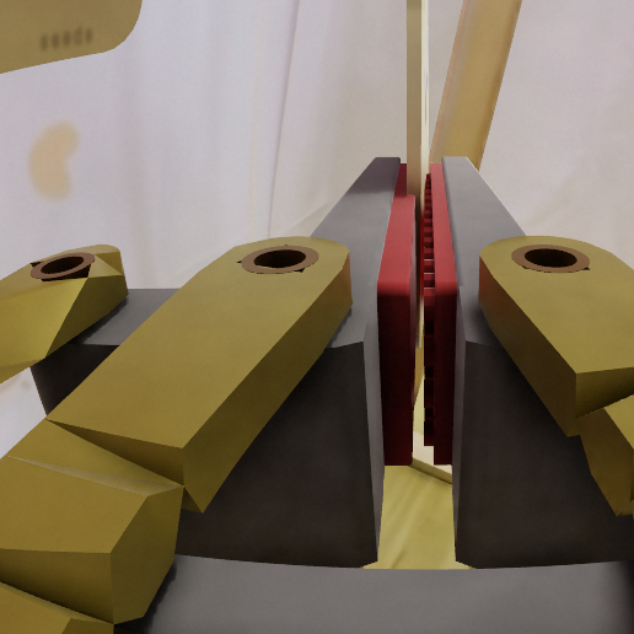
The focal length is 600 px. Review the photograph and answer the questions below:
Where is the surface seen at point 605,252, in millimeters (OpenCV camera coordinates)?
(22, -5, 42)

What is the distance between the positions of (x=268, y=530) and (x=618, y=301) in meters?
0.04

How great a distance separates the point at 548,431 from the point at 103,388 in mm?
32

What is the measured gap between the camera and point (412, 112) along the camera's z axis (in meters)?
0.08

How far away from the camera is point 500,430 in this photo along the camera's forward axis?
43 millimetres

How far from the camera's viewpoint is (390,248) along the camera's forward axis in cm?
6.2

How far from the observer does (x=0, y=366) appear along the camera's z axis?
40mm

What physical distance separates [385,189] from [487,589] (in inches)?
2.60

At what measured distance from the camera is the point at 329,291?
0.133 ft

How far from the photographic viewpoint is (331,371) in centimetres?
4.3

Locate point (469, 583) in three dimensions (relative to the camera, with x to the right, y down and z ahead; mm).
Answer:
(6, 11, 23)

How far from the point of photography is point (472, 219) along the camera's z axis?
67 mm

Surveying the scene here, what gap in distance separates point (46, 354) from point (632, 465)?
0.126ft

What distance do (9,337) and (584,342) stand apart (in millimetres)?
39

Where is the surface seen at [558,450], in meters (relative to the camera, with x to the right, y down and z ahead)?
(0.019, 0.010, 0.043)

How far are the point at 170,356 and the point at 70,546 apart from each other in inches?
0.56

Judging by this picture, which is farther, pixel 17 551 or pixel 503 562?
pixel 503 562

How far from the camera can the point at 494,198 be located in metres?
0.07

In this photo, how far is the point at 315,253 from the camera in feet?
0.15
